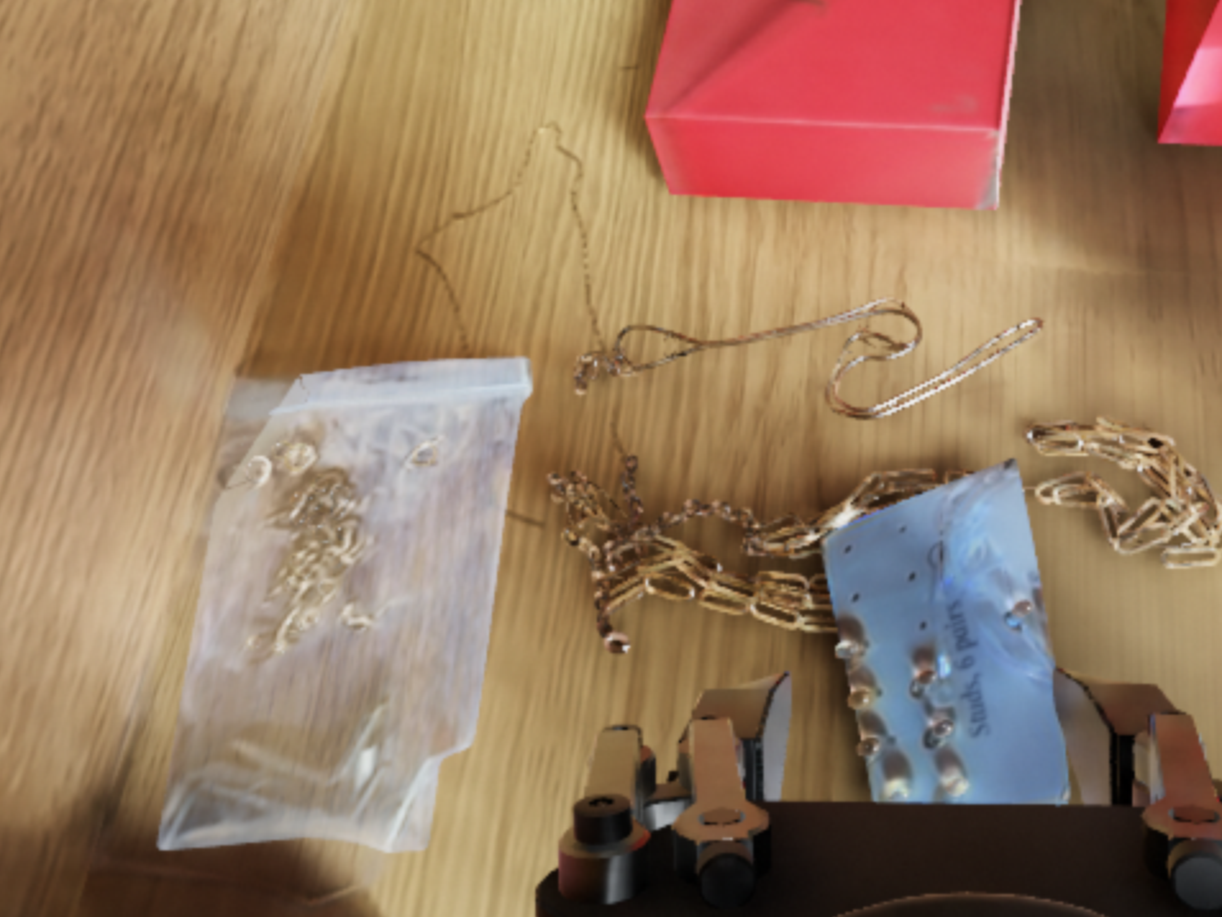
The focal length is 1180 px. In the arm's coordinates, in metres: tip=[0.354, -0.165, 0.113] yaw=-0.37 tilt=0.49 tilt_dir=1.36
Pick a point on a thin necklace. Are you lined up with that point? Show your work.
Thin necklace: at (590, 359)
Where the gripper would land: (927, 707)
Gap right in the image ≈ -0.090 m
Gap up in the image ≈ 0.099 m
Image right, in the arm's axes = (cos(yaw), sin(yaw)) = (cos(-0.37), sin(-0.37)) = (0.932, -0.362)
Image up, in the arm's axes = (-sin(yaw), cos(yaw)) = (0.362, 0.932)
Move = gap right × image right + gap up × image up = -0.090 × (0.932, -0.362) + 0.099 × (0.362, 0.932) = (-0.048, 0.125) m
Target = tip + move = (0.354, -0.165) + (-0.048, 0.125) = (0.306, -0.040) m
Length of the move = √((-0.048)² + 0.125²) = 0.134 m
Lined up (within 0.02 m)? 0.134 ≥ 0.02, so no
